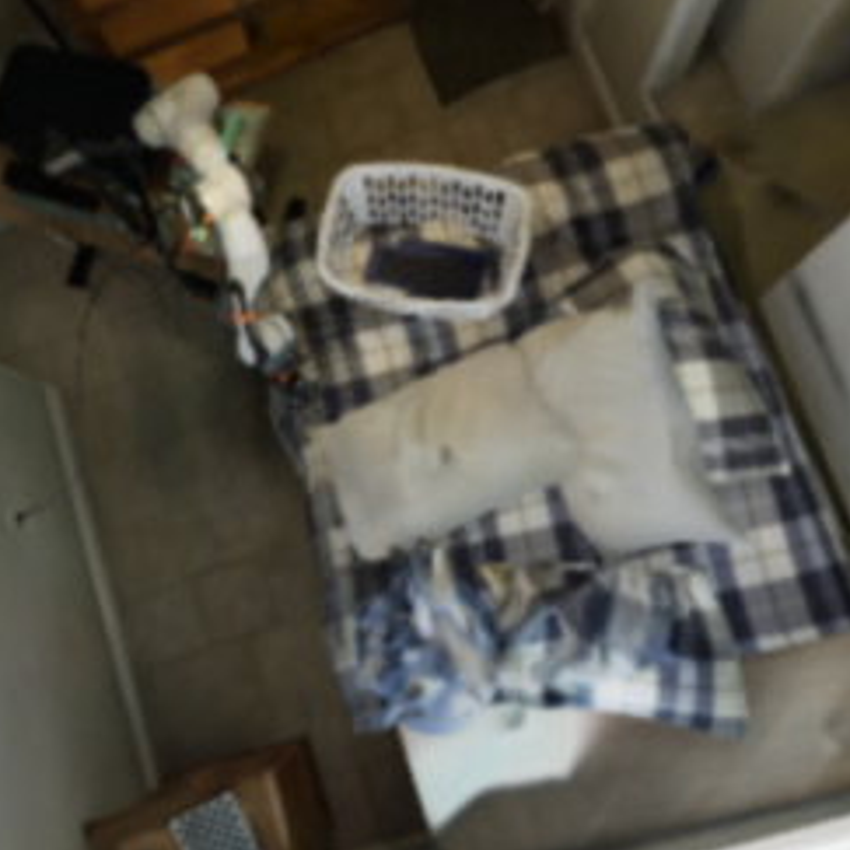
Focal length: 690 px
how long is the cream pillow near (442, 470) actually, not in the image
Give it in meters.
0.67
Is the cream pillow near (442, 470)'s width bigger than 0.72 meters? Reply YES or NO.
NO
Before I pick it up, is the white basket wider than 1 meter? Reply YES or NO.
NO
